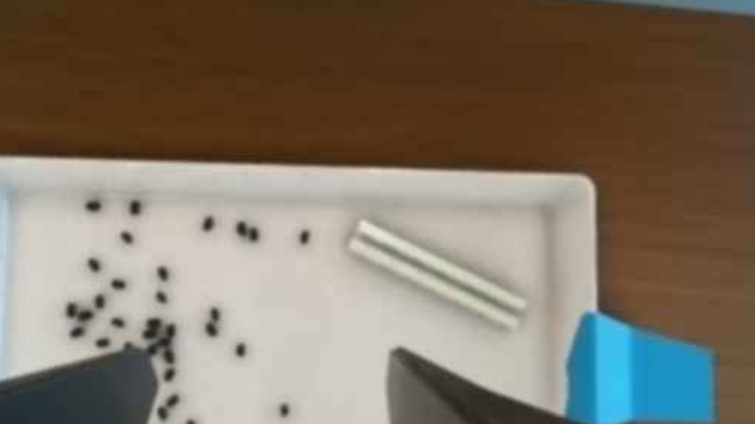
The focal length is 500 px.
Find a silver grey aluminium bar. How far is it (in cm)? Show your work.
Location: (392, 259)
Opposite edges: (354, 234), (517, 315)
Span in pixels = sqrt((517 - 354)**2 + (315 - 234)**2) = 182 px
Actual span ~ 12.1 cm
Depth = focal length * actual span / span in pixels = 500 * 12.1 / 182 = 33.2 cm
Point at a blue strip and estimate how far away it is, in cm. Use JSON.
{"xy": [663, 382], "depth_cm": 35.2}
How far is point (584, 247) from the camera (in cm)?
32.3
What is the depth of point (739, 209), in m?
0.362
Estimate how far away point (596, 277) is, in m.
0.353
